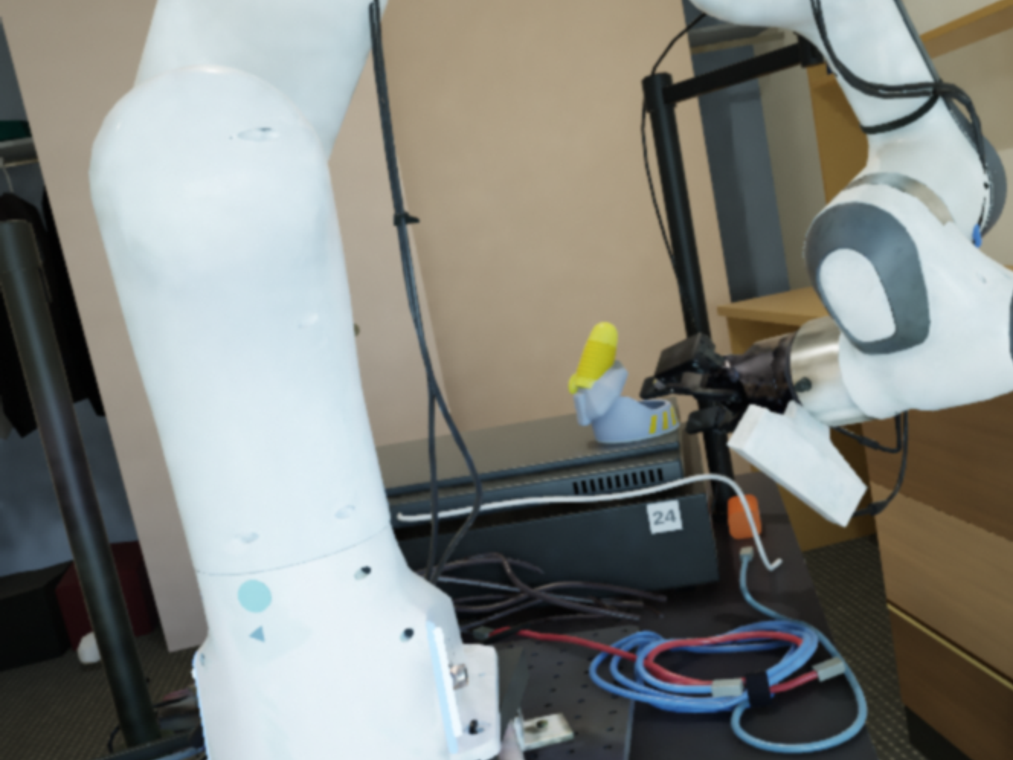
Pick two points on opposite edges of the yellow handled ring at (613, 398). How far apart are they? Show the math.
Real span ≈ 10.4 cm
Edge pixels: (581, 354), (643, 439)
Span in pixels = sqrt((643 - 581)^2 + (439 - 354)^2) = 105 px
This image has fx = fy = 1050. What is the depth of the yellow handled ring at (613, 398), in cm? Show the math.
Distance from the camera = focal length * real span / span in pixels = 1050 * 10.4 / 105 = 104.0 cm
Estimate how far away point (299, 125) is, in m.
0.467
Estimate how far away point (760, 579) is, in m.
1.008
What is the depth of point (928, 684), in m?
1.866
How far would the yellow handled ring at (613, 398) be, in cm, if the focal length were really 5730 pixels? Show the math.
Distance from the camera = focal length * real span / span in pixels = 5730 * 10.4 / 105 = 567.5 cm
